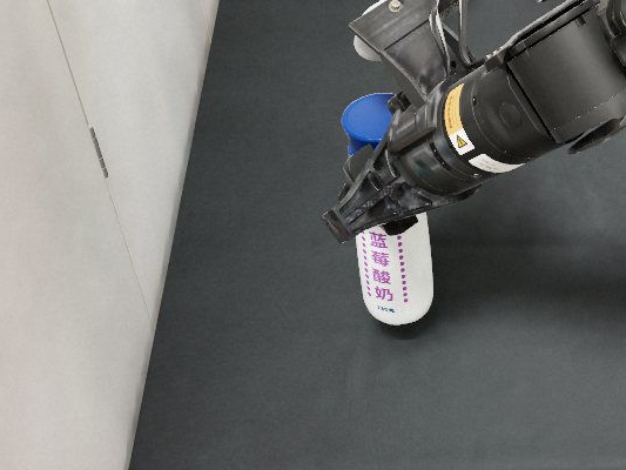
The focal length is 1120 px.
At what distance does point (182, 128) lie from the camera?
1030 mm

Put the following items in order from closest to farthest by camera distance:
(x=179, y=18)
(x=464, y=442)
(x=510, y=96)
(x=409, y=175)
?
(x=510, y=96) → (x=409, y=175) → (x=464, y=442) → (x=179, y=18)

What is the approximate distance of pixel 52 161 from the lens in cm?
67.2

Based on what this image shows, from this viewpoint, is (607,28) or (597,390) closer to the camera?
(607,28)

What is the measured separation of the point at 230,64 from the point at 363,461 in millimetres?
493

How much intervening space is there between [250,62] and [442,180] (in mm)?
513

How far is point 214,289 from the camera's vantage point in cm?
89.3

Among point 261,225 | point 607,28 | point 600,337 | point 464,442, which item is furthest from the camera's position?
point 261,225

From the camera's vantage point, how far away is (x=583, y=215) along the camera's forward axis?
0.905 m

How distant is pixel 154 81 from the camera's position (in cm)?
93.3

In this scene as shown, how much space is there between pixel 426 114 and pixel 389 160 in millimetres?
54

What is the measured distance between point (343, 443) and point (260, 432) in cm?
6.0

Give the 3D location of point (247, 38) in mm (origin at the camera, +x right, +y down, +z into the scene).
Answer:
(-67, -201, 1143)

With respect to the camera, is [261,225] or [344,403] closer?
[344,403]

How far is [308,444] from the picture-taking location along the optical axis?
776mm

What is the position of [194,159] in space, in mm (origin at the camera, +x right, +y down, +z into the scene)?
(-108, -69, 1013)

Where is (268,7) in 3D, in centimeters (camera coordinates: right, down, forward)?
(-4.7, -24.0, 117.9)

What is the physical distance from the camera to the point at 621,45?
0.494m

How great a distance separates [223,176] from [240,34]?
0.221 meters

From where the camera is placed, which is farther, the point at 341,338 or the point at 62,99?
the point at 341,338

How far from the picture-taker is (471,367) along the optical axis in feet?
2.652

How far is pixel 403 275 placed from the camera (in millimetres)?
763

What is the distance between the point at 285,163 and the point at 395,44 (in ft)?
1.245
